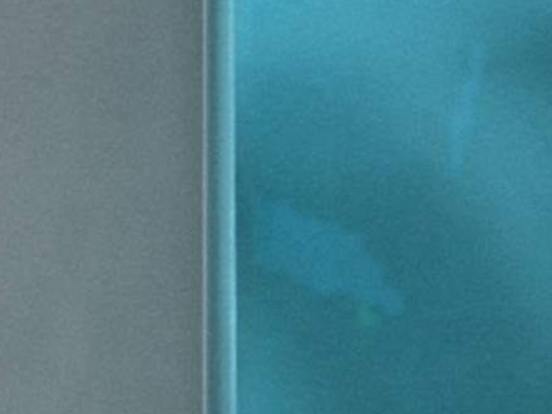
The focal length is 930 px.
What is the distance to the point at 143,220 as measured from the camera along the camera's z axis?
22.1cm

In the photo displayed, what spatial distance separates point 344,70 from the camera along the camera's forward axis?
238 millimetres

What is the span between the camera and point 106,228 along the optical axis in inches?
8.62

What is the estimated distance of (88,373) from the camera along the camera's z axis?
208mm

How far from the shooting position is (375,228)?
0.23 metres

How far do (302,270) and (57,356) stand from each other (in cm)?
6.1

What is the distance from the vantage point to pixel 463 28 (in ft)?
0.81

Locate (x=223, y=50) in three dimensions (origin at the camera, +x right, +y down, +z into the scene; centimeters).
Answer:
(-0.7, -2.0, 11.9)

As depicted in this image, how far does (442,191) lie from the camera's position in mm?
233

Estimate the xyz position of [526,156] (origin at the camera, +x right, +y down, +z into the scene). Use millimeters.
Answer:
(62, -12, 240)

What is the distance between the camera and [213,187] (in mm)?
114

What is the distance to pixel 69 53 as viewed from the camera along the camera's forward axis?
0.23 meters

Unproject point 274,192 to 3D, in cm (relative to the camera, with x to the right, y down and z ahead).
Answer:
(-0.1, -0.3, 22.6)
